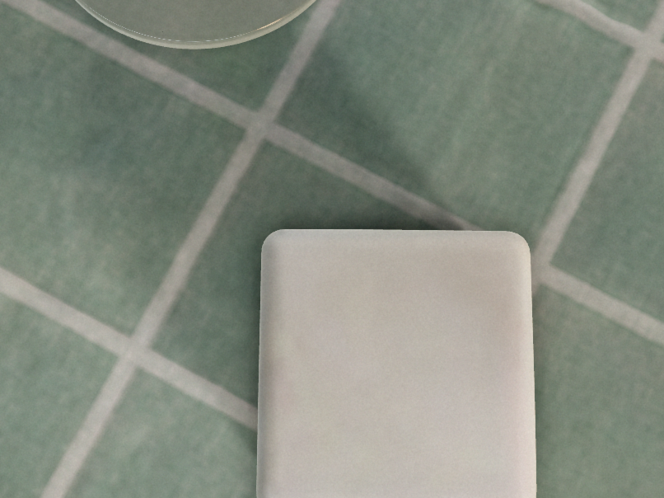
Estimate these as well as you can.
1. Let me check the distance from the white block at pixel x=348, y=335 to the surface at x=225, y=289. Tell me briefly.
Close to 34 mm.
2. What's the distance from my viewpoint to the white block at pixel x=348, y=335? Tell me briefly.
Maybe 110 mm.
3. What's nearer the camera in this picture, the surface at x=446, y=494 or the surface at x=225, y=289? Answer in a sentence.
The surface at x=446, y=494 is closer to the camera.
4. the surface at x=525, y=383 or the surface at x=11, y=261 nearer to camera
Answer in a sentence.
The surface at x=525, y=383 is closest.
